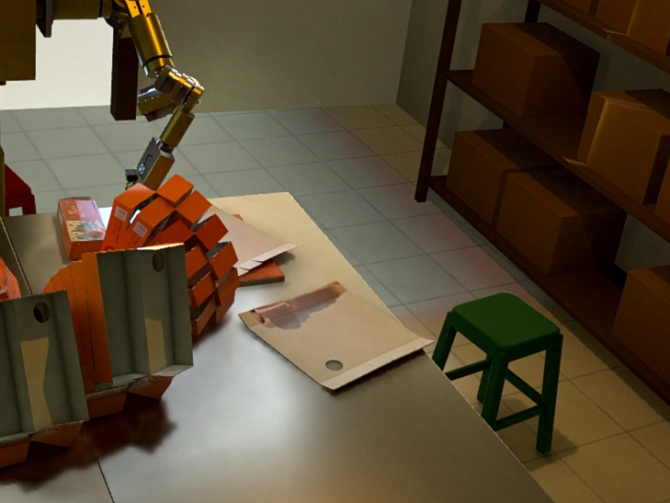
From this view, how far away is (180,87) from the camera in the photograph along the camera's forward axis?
2.56 metres

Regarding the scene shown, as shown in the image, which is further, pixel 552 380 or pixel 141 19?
pixel 552 380

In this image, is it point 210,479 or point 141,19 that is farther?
point 141,19

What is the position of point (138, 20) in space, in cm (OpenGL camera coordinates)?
(-51.3, 60.2, -289.1)

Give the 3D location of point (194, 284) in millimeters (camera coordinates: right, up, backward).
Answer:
(-315, -74, -2504)

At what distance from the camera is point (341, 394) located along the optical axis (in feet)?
7.83

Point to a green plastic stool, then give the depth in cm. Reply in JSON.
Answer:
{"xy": [483, 322], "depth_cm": 323.9}

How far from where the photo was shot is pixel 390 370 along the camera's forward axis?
8.158ft

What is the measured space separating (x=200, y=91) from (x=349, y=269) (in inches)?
24.24

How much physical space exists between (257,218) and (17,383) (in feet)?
3.60

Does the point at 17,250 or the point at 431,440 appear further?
the point at 17,250

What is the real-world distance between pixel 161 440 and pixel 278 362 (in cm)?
37.0

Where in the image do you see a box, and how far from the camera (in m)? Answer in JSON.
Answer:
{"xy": [129, 300], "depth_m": 2.170}

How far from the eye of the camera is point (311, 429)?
2.27m

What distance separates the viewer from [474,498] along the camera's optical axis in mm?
2141

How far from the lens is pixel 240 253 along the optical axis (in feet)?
9.26

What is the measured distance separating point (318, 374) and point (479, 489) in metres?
0.46

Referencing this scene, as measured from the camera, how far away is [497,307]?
3.32m

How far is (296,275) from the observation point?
9.194 ft
